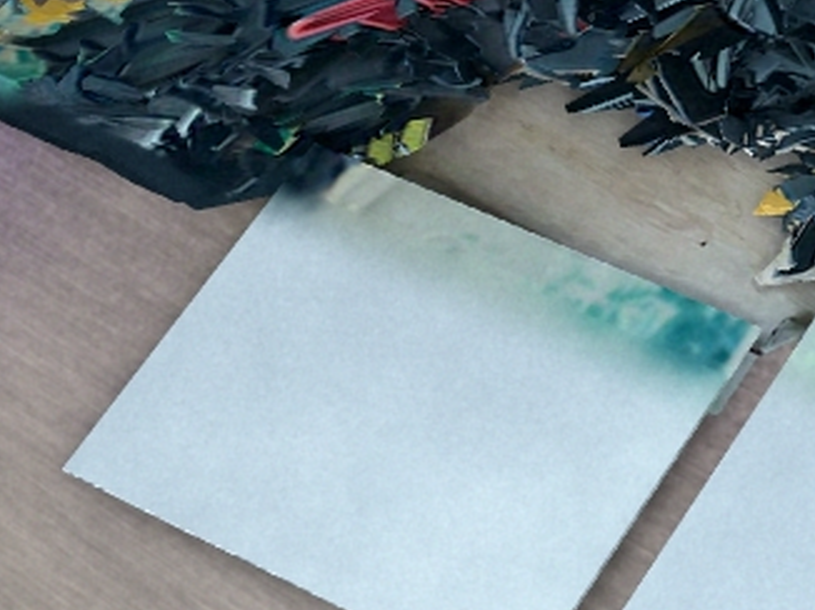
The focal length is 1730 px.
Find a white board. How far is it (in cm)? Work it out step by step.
Position in the image: (381, 358)
Opposite edges: (315, 594), (501, 220)
Apparent size = √((501 − 315)² + (594 − 220)²) = 418 px
Physical size ≈ 29.7 cm
Distance from the camera = focal length × physical size / apparent size = 1730 × 29.7 / 418 = 122.9 cm
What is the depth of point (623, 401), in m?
1.19
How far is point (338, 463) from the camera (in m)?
1.19
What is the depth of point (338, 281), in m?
1.25
